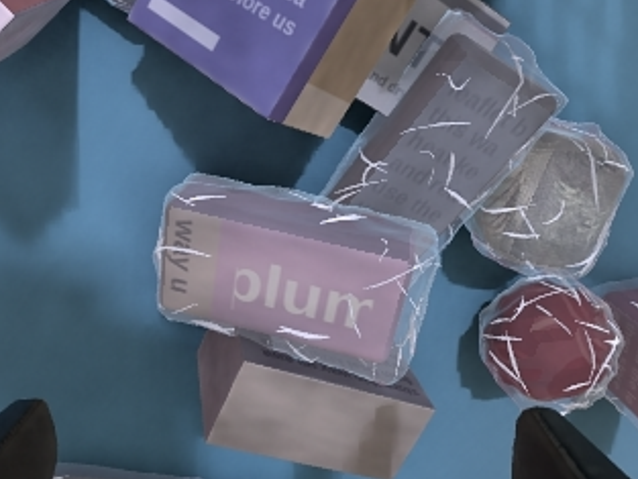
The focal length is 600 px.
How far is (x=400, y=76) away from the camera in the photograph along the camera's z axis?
0.507ft

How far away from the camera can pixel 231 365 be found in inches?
6.10

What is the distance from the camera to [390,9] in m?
0.123

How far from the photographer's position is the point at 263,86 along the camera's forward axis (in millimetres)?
111

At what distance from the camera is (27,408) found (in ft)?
0.307

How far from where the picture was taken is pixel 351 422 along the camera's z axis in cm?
16.4

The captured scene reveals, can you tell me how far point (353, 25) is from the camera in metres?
0.115

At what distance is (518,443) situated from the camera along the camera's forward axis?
0.343ft

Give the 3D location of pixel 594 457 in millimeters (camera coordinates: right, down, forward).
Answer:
(38, 30, 89)

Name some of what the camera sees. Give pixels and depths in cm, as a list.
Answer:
- pink box (261, 253): 14.5 cm
